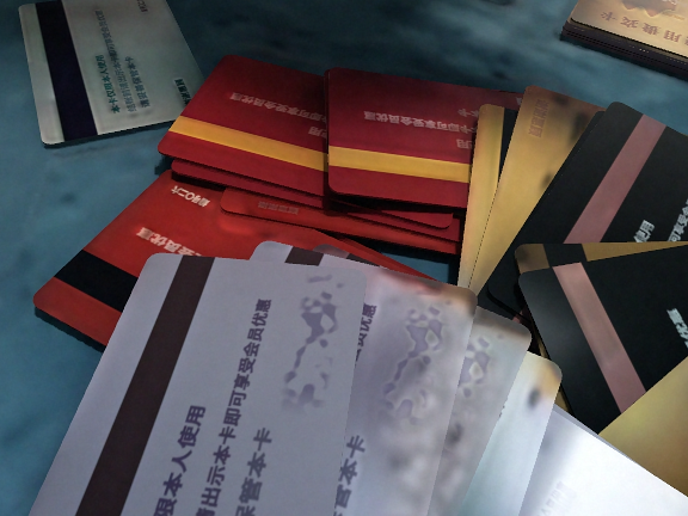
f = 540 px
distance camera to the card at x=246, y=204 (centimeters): 14.6
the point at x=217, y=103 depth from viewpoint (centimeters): 16.7
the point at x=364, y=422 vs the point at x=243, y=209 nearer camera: point at x=364, y=422
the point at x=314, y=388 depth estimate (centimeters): 10.7
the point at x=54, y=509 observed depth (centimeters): 9.5
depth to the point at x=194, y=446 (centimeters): 10.1
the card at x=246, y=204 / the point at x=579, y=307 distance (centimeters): 8.7
